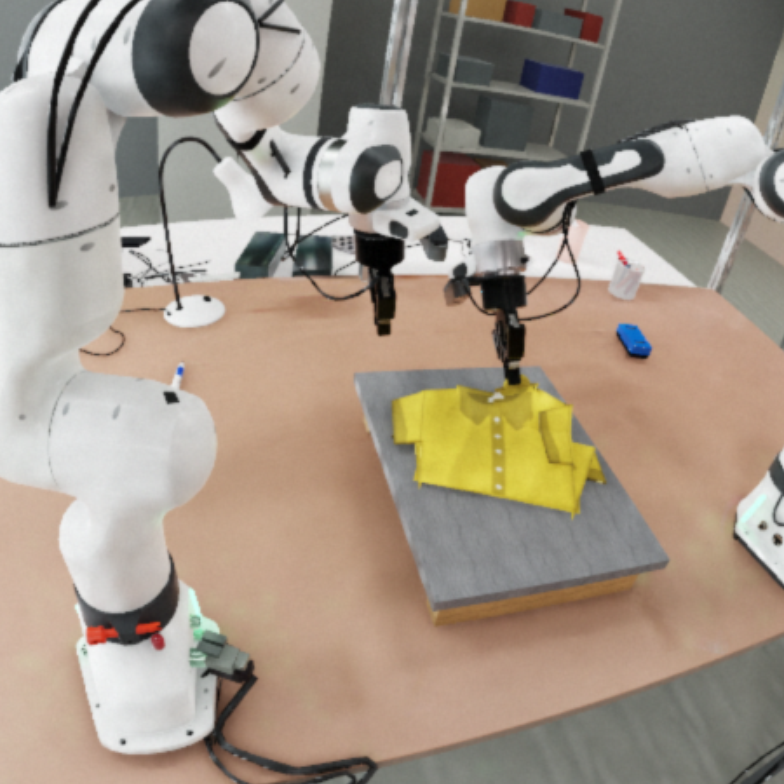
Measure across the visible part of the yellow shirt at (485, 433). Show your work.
True span ≈ 33.5 cm
Edges: (392, 415), (597, 456)
Span in pixels = √((597 - 392)² + (456 - 415)²) = 209 px
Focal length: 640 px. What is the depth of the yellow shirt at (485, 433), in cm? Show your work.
Depth = focal length · true span / span in pixels = 640 · 33.5 / 209 = 102.6 cm
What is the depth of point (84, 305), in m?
0.40
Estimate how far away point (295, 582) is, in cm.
85.7
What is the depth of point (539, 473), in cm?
94.8
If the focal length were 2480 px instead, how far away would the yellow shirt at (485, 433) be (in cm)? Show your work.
Depth = focal length · true span / span in pixels = 2480 · 33.5 / 209 = 397.5 cm
